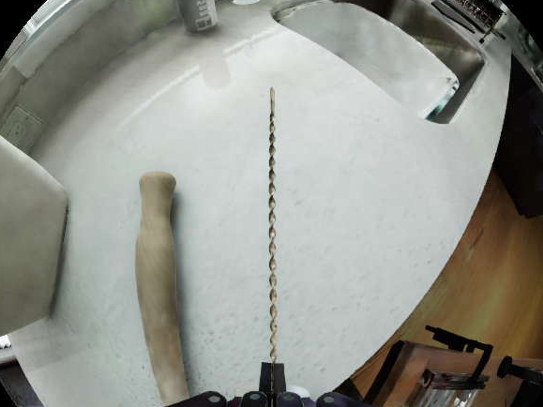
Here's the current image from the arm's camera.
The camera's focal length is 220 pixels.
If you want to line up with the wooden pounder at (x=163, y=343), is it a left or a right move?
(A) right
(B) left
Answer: (B) left
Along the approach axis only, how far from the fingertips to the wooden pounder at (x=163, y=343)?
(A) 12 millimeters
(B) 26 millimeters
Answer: (B) 26 millimeters
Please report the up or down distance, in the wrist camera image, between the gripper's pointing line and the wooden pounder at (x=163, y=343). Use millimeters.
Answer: 3 millimeters up.
